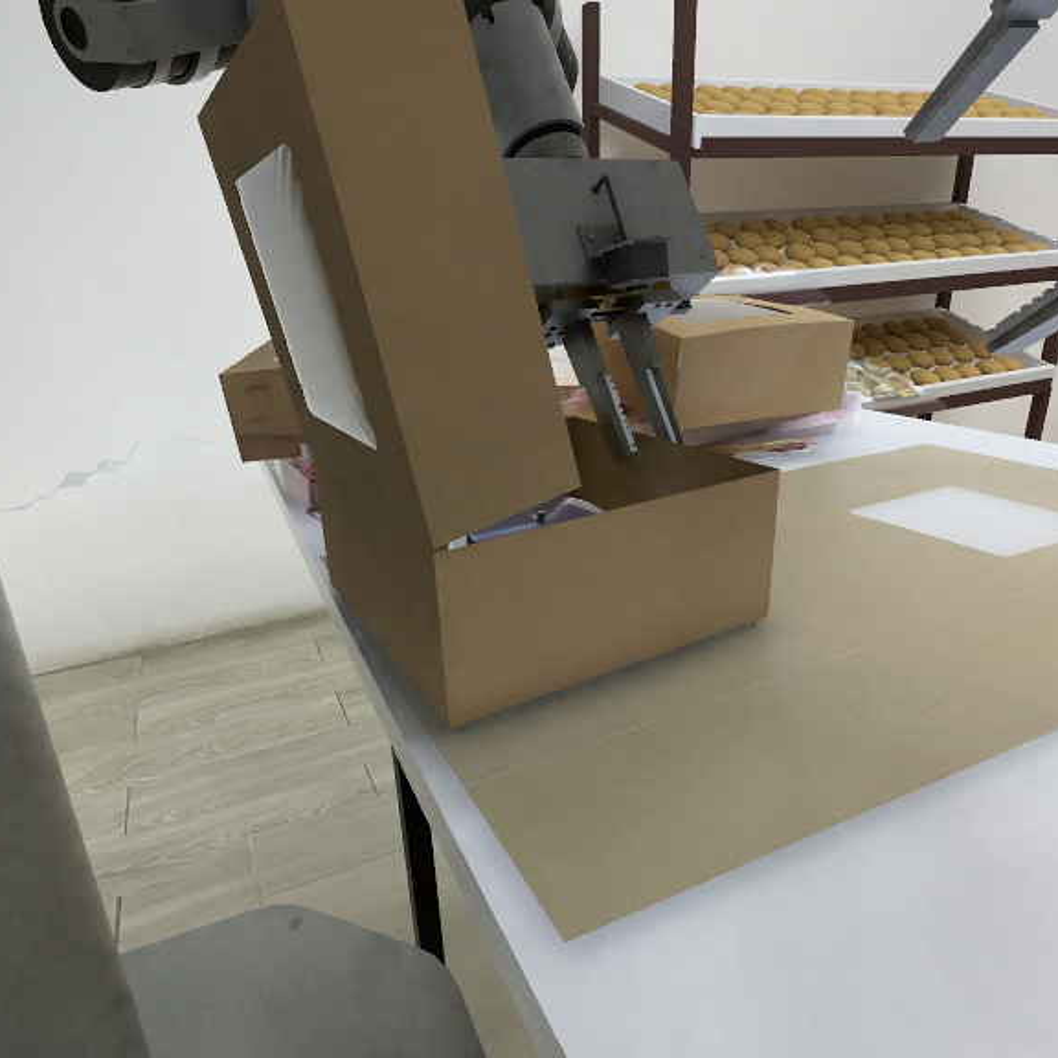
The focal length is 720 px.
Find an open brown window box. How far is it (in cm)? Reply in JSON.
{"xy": [324, 223], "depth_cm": 20.9}
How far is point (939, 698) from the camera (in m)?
0.263
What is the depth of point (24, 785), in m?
0.273
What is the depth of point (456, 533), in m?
0.238
